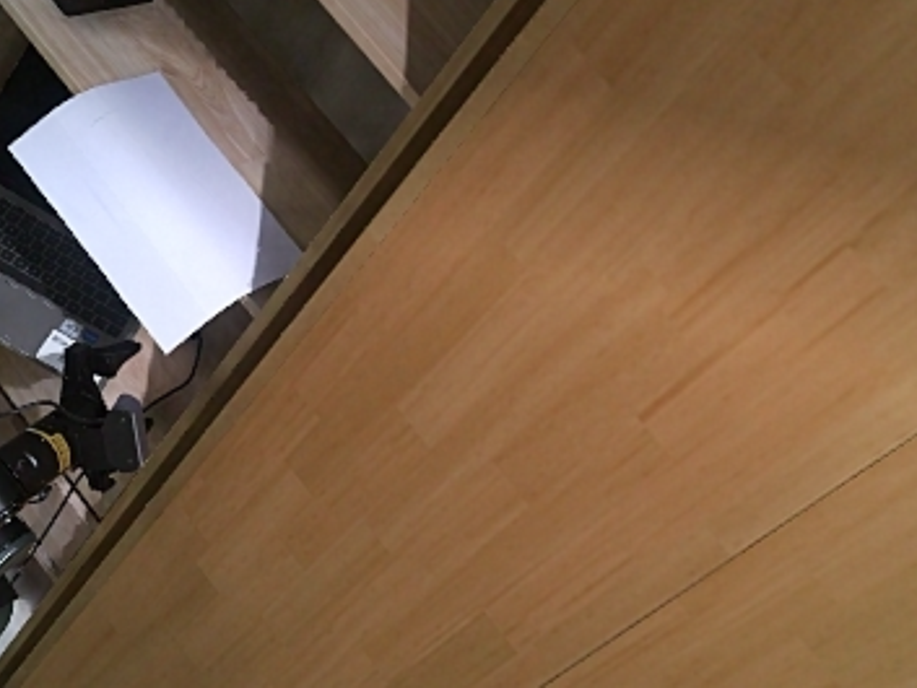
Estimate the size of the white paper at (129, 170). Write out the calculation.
Real size ~ 29.5 cm
Edge pixels: (72, 98), (233, 302)
Apparent size = sqrt((233 - 72)**2 + (302 - 98)**2) = 260 px
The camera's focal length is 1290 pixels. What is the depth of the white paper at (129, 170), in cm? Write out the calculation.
Distance from the camera = focal length * real size / apparent size = 1290 * 29.5 / 260 = 146.4 cm
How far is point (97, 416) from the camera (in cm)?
128.9
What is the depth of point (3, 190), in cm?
170.8
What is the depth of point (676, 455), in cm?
99.1
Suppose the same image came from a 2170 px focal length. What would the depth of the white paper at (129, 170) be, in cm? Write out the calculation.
Distance from the camera = focal length * real size / apparent size = 2170 * 29.5 / 260 = 246.2 cm
